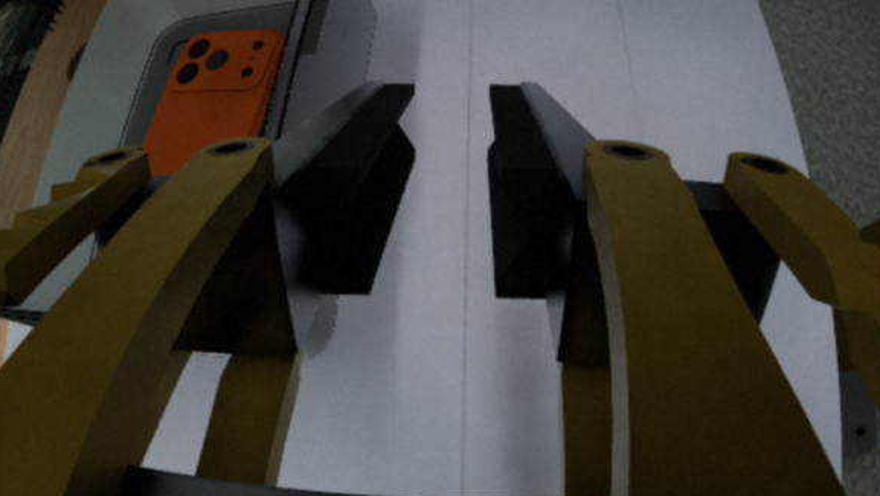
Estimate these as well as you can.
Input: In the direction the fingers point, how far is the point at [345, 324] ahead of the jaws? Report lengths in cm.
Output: Approx. 7.2 cm.
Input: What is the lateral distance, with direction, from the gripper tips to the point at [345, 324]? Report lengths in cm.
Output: Something like 5.7 cm left.
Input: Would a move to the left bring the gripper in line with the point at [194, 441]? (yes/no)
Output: yes
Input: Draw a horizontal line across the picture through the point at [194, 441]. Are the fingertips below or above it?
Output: In the picture, the fingertips are above the point at [194, 441].
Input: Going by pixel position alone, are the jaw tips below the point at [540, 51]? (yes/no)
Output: Yes.
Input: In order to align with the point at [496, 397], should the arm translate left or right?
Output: Right.
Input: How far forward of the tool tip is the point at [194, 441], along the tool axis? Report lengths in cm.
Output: That'd be 3.0 cm.
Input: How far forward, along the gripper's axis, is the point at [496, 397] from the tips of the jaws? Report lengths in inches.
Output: 1.8 in forward.
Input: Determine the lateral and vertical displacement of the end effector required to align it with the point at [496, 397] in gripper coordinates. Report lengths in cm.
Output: The gripper should go 1.4 cm right and 13.4 cm down.
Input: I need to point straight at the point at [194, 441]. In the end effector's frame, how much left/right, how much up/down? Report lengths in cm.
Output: Aligning the claw with the point at [194, 441] in the end effector's frame takes 13.7 cm left and 15.6 cm down.
